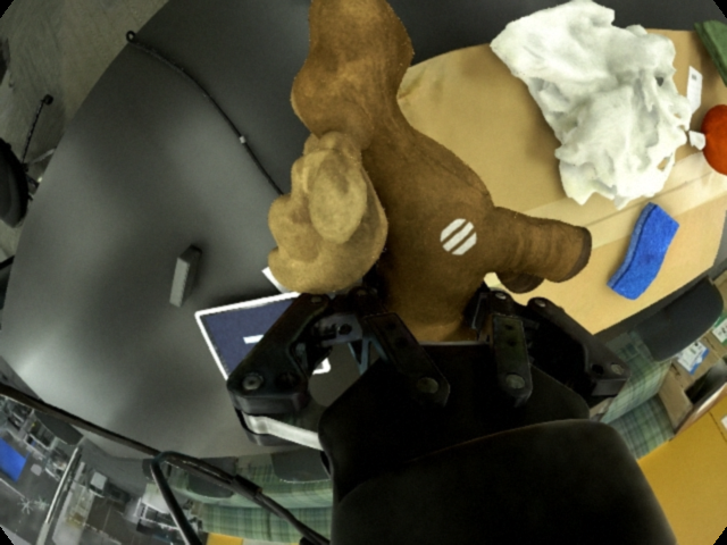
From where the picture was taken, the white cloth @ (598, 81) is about 14.3 centimeters away.
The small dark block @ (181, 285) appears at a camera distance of 53.4 centimeters.
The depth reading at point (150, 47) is 33.7 centimeters.
